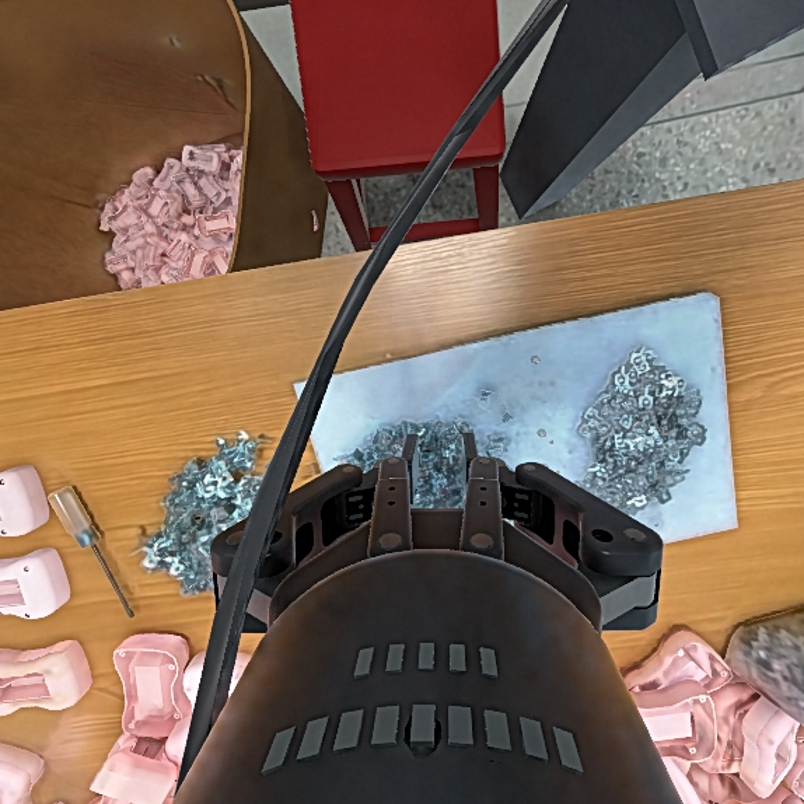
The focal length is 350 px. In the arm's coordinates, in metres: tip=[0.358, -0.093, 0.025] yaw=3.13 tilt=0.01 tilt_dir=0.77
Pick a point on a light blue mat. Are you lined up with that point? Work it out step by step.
Light blue mat: pixel (682, 348)
Where the gripper would land: (441, 414)
Error right in the image ≈ 0.174 m
Error up in the image ≈ 0.050 m
Image right, in the arm's axes = (cos(yaw), sin(yaw)) = (cos(3.13), sin(3.13)) = (-1.000, 0.012)
Image up, in the arm's axes = (-sin(yaw), cos(yaw)) = (-0.012, -1.000)
Move = error right × image right + error up × image up = 0.174 × (-1.000, 0.012) + 0.050 × (-0.012, -1.000) = (-0.175, -0.048) m
New position = tip + move = (0.358, -0.093) + (-0.175, -0.048) = (0.183, -0.141) m
Distance to move = √((-0.175)² + (-0.048)²) = 0.181 m
Lined up (within 0.02 m)? 0.181 ≥ 0.02, so no
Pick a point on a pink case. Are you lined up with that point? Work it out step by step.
Pink case: pixel (759, 762)
Where the gripper would land: (441, 414)
Error right in the image ≈ 0.251 m
Error up in the image ≈ -0.274 m
Image right, in the arm's axes = (cos(yaw), sin(yaw)) = (cos(3.13), sin(3.13)) = (-1.000, 0.012)
Image up, in the arm's axes = (-sin(yaw), cos(yaw)) = (-0.012, -1.000)
Move = error right × image right + error up × image up = 0.251 × (-1.000, 0.012) + (-0.274) × (-0.012, -1.000) = (-0.248, 0.277) m
New position = tip + move = (0.358, -0.093) + (-0.248, 0.277) = (0.110, 0.184) m
Distance to move = √((-0.248)² + 0.277²) = 0.372 m
Lined up (within 0.02 m)? 0.372 ≥ 0.02, so no
